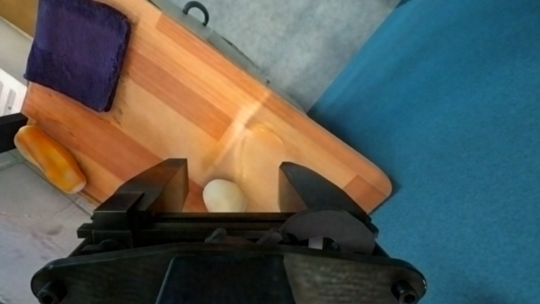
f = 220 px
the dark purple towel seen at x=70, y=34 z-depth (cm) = 18.3
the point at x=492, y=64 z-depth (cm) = 25.6
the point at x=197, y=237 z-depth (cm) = 7.3
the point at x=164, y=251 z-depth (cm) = 5.4
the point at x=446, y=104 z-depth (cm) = 27.4
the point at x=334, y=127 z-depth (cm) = 48.9
